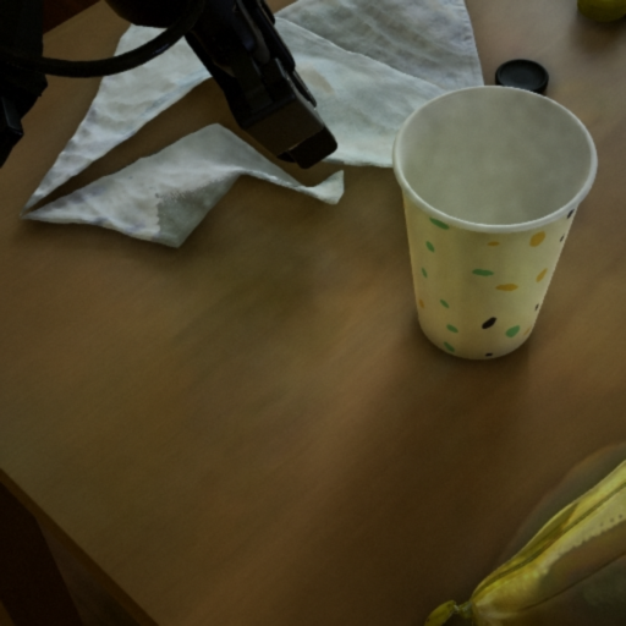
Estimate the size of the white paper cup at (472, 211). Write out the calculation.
Physical size ≈ 12.8 cm
Endpoints: (423, 331), (523, 89)
Size in pixels = √((523 − 423)² + (331 − 89)²) = 262 px
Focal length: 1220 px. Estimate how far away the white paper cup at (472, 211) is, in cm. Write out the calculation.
Depth = focal length × physical size / size in pixels = 1220 × 12.8 / 262 = 59.6 cm
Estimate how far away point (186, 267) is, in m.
0.654
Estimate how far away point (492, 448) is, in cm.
57.4
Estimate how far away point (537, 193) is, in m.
0.592
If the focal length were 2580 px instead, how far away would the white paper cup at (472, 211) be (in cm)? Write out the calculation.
Depth = focal length × physical size / size in pixels = 2580 × 12.8 / 262 = 126.0 cm
